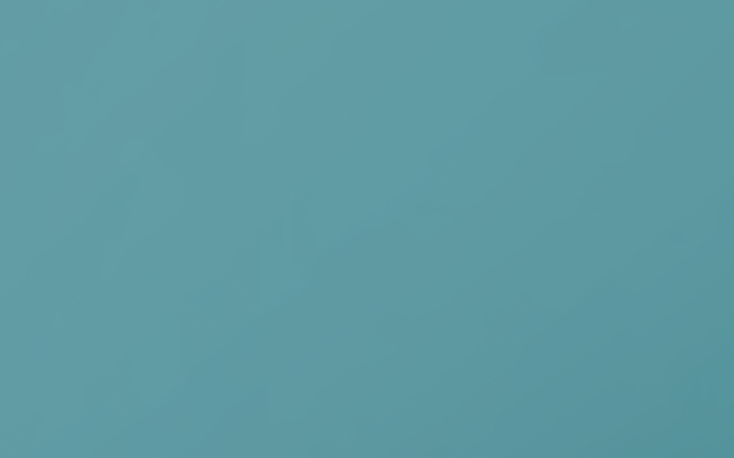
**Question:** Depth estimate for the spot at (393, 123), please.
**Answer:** 34.4 cm

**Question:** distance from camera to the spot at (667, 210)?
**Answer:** 32.9 cm

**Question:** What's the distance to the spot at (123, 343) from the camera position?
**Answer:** 36.9 cm

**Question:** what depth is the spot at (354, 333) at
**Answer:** 35.2 cm

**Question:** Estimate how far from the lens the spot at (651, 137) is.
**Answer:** 32.8 cm

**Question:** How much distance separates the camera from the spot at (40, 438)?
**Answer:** 37.9 cm

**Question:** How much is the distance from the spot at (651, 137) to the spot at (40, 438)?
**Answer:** 7.0 cm

